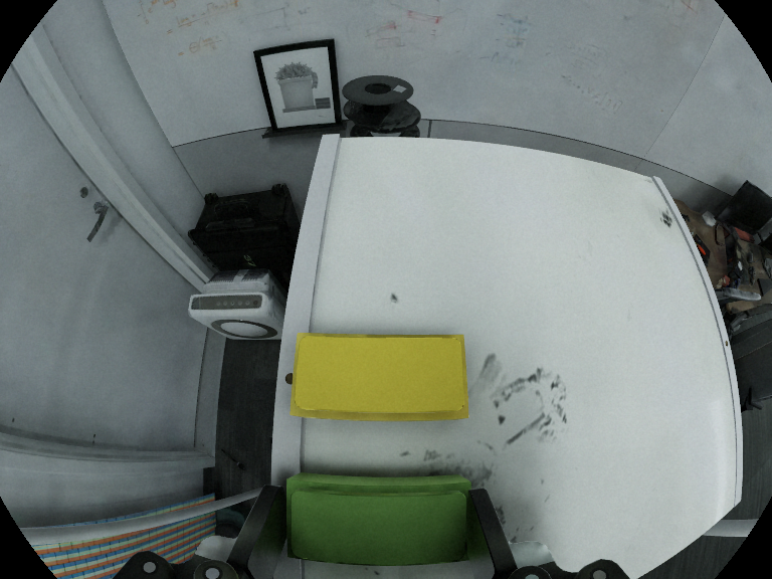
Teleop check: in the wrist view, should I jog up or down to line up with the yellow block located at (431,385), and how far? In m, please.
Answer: up: 0.045 m
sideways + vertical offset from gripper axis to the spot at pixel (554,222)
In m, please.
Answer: right: 0.107 m and up: 0.110 m
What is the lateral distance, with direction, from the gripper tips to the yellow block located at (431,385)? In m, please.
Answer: right: 0.019 m
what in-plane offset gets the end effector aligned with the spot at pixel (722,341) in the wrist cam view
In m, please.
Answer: right: 0.256 m and up: 0.036 m
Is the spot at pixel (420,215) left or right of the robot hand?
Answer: right
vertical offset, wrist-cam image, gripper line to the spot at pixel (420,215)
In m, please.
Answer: up: 0.110 m
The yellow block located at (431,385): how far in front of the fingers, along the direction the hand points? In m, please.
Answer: 0.009 m
